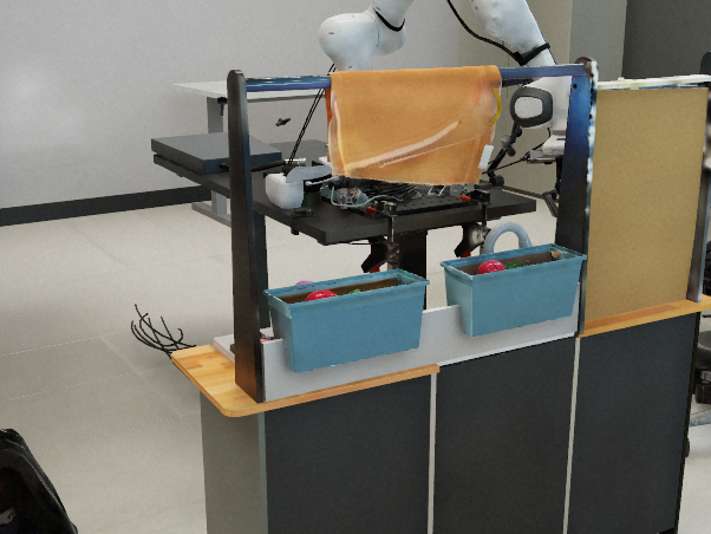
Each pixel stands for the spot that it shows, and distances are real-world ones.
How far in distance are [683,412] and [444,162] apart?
0.877m

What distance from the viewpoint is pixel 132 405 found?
2830 millimetres

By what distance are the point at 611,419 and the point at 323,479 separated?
0.670m

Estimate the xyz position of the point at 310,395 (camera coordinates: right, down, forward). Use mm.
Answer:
(-74, 210, 1514)

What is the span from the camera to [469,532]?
70.27 inches

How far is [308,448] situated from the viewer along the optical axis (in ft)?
5.088

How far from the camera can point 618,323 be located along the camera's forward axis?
1.838 meters

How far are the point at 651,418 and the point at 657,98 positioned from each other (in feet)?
2.214

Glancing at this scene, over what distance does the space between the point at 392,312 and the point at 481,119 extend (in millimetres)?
362

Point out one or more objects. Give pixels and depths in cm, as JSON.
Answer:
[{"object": "dark grey flat box", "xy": [178, 148], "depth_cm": 286.9}, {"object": "toy kitchen", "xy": [495, 448], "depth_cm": 176.5}, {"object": "blue planter box", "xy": [399, 321], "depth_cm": 153.5}, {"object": "tap spout", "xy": [514, 227], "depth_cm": 173.2}, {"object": "orange towel", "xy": [417, 145], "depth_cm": 152.7}]

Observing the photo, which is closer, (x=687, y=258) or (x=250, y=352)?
(x=250, y=352)

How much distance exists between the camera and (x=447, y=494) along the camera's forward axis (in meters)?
1.732

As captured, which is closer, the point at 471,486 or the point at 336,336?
the point at 336,336

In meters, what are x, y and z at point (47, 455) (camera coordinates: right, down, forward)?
(-0.841, 0.515, 2.525)

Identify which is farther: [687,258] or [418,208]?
[418,208]

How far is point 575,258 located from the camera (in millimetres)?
1679

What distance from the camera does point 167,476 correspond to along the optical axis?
2411 mm

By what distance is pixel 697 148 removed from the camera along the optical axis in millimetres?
1877
